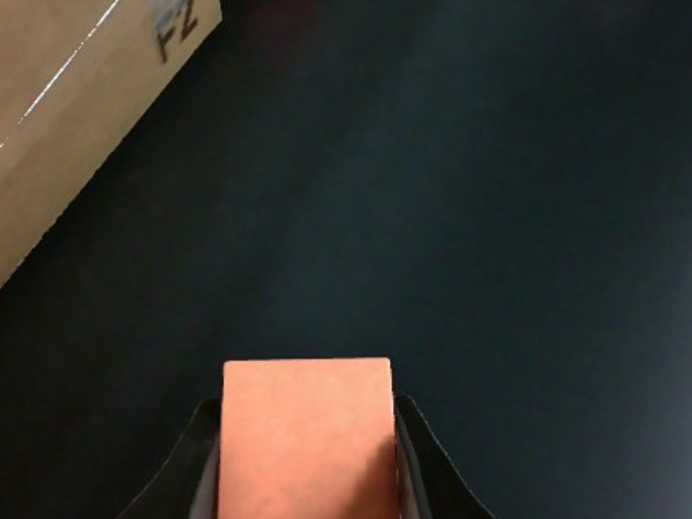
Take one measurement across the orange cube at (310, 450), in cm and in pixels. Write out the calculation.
Real size ≈ 3.5 cm
Edges: (218, 453), (396, 448)
Size in pixels = √((396 - 218)² + (453 - 448)²) = 178 px
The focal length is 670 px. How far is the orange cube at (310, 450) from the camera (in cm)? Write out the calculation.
Depth = focal length · real size / size in pixels = 670 · 3.5 / 178 = 13.2 cm
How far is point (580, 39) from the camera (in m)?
0.262
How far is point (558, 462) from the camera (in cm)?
19.2
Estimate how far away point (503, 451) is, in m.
0.193
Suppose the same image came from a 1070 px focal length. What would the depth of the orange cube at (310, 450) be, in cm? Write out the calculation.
Depth = focal length · real size / size in pixels = 1070 · 3.5 / 178 = 21.0 cm
